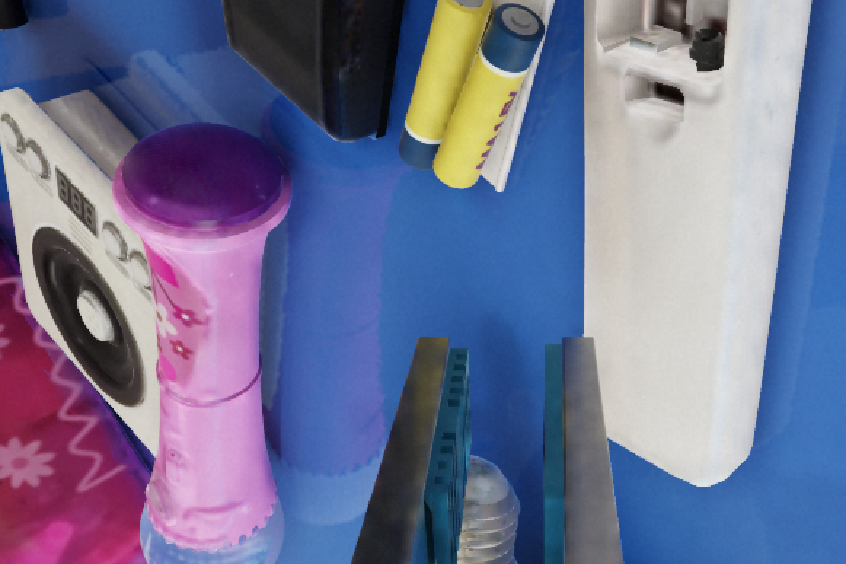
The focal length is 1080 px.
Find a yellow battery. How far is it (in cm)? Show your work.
Pixel: (463, 139)
Endpoints: (464, 85), (510, 106)
Size in the image = √((510 - 464)² + (106 - 85)²) = 51 px
Physical size ≈ 1.0 cm
Distance from the camera = focal length × physical size / size in the image = 1080 × 1.0 / 51 = 21.2 cm
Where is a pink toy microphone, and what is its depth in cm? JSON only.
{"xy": [211, 384], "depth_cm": 32.2}
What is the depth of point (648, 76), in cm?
17.5
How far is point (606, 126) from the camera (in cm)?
18.7
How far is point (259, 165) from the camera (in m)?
0.28
